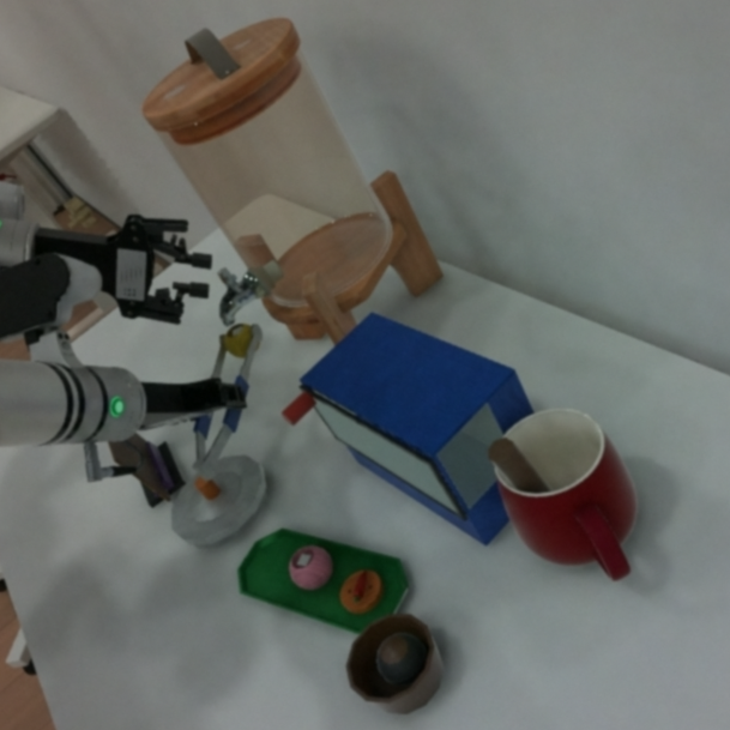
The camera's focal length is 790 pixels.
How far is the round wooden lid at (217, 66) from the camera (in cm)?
67.8
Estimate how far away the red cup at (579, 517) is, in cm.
55.1
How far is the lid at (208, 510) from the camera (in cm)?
74.6
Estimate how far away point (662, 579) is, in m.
0.544
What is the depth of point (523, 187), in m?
0.697
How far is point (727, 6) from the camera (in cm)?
41.7
